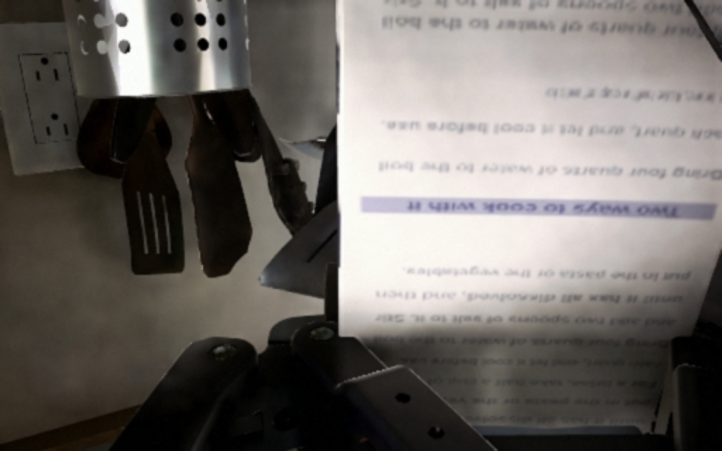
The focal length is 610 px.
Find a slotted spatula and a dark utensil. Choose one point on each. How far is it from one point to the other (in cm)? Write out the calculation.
Slotted spatula: at (160, 181), depth: about 47.7 cm
Dark utensil: at (138, 113), depth: about 39.2 cm
Offset in the image plane: about 4.0 cm
Depth offset = 47.7 - 39.2 = 8.5 cm
Distance = sqrt(offset in the image plane^2 + depth offset^2) = sqrt(4.0^2 + 8.5^2) = 9.4 cm
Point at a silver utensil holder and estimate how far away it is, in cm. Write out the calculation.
Position in the image: (154, 31)
Edge pixels: (70, 49), (249, 49)
Span in the image = 249 - 70 = 179 px
Real span: about 11.3 cm
Distance from the camera = focal length * real span / span in the image = 610 * 11.3 / 179 = 38.5 cm
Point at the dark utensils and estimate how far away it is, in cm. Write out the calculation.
Position in the image: (233, 226)
Edge pixels: (203, 101), (230, 271)
Span in the image = sqrt((230 - 203)^2 + (271 - 101)^2) = 172 px
Real span: about 12.2 cm
Distance from the camera = focal length * real span / span in the image = 610 * 12.2 / 172 = 43.3 cm
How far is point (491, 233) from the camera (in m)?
0.107
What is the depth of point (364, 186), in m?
0.103
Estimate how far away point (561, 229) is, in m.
0.107
